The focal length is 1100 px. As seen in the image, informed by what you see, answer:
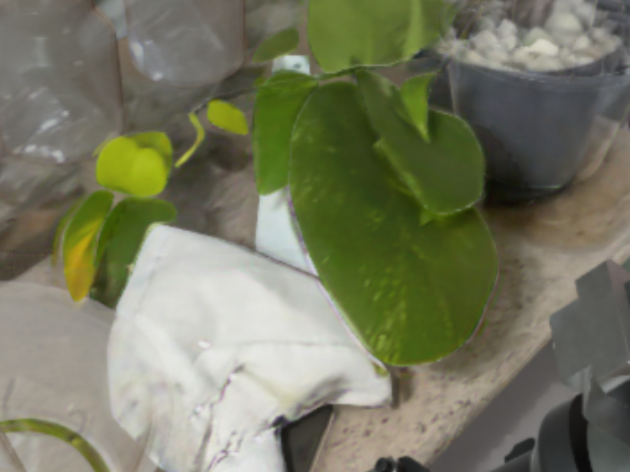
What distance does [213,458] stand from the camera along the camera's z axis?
60.4cm

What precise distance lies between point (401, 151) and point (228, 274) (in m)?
0.138

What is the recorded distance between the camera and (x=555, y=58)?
31.69 inches

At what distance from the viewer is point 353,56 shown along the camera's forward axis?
0.805 m

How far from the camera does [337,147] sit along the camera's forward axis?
0.737m

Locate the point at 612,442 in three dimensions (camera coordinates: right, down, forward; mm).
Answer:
(90, 62, 327)

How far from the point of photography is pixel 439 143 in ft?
2.377

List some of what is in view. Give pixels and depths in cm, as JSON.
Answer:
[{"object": "potted plant", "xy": [527, 74], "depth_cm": 78.6}]

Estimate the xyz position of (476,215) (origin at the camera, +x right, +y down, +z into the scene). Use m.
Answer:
(0.099, -0.012, 0.678)

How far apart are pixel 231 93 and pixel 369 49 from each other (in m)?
0.106

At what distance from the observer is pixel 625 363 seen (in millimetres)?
281

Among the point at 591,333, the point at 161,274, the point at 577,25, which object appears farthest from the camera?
the point at 577,25

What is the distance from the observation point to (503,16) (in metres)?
0.846

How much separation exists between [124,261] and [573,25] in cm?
37.3

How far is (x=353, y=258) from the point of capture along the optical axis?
642mm

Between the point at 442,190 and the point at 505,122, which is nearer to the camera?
the point at 442,190

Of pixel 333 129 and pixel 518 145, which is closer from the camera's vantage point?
pixel 333 129

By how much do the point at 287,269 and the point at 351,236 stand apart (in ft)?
0.316
